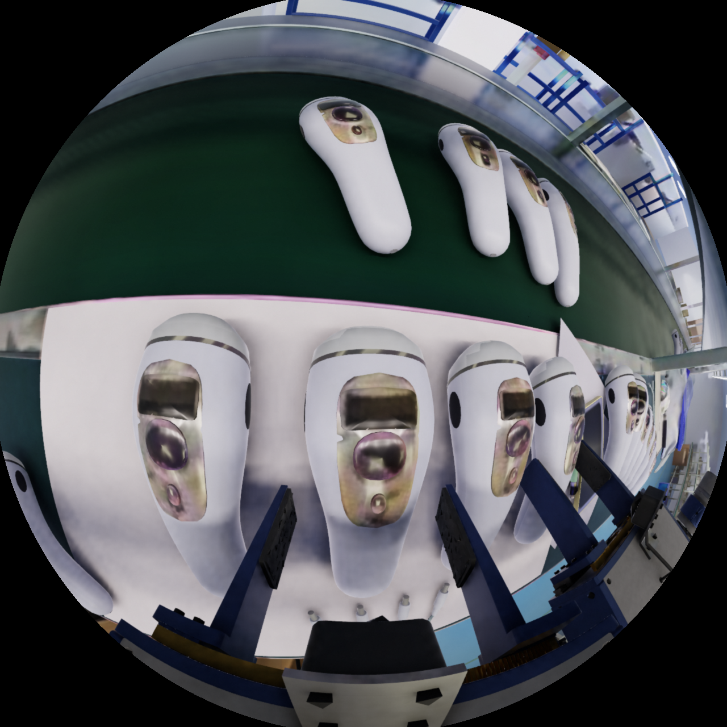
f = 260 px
Query: Compare the depth of the surface at 500,576 and the surface at 346,372; which is closer to the camera?
Result: the surface at 500,576
Query: Quick one: the surface at 301,90 or the surface at 533,538, which is farther out from the camera?
Result: the surface at 301,90
Query: What's the distance to the surface at 431,306 from the camera position? Give it in cm.
Result: 19.9 cm
Query: Along the viewing direction, how far away is the surface at 256,483? Give it in cm.
Result: 14.6 cm
Query: Where along the depth axis is the surface at 426,508, counting from the camera? Give it in cm.
Result: 17.5 cm
Query: Estimate the true distance between the surface at 426,508 and the surface at 500,576. Give it in cm.
Result: 12.0 cm
